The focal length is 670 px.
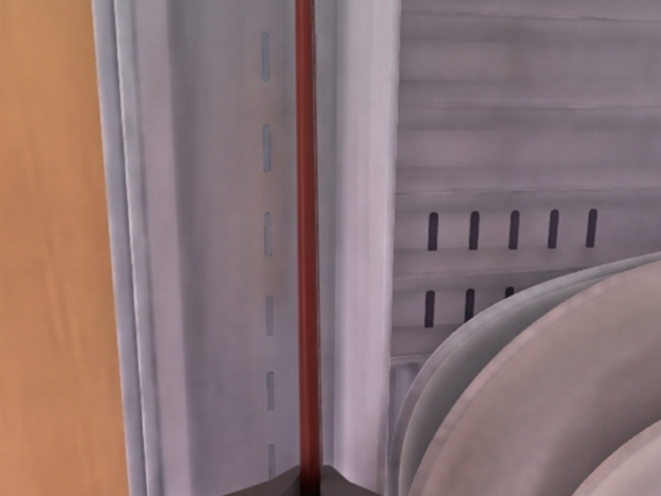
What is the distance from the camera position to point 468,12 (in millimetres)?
189

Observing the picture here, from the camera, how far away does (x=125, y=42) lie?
140 millimetres

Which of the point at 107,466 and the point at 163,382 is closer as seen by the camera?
the point at 163,382

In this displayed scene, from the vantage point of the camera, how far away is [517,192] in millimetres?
206

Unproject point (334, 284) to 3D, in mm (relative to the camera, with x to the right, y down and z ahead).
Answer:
(1, 11, 205)

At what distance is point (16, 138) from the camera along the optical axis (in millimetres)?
214

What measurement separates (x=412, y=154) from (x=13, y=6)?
129 mm

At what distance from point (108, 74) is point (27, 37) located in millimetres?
80

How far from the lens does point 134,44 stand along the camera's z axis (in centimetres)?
14.1

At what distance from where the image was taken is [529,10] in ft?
0.638

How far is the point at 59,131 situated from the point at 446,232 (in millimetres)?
127

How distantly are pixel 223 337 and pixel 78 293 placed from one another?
0.060 metres

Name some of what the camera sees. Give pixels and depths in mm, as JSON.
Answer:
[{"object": "chopstick", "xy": [304, 2], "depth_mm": 151}]

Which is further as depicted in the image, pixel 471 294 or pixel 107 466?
pixel 107 466

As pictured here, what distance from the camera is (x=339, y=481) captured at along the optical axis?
16.6cm

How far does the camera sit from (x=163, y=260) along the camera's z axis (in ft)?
0.548

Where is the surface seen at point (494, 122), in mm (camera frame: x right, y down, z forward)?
(50, -38, 202)

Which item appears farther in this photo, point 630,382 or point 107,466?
point 107,466
